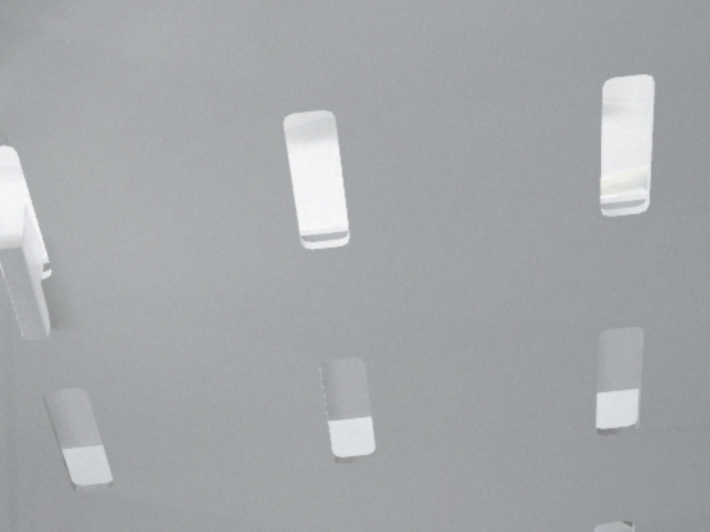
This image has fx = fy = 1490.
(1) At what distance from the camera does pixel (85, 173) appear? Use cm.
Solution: 18.7
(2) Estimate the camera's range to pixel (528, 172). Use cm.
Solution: 19.1
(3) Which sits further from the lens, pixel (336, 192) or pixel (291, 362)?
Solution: pixel (336, 192)
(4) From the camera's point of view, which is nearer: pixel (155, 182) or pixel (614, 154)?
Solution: pixel (155, 182)
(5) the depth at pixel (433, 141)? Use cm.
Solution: 18.7
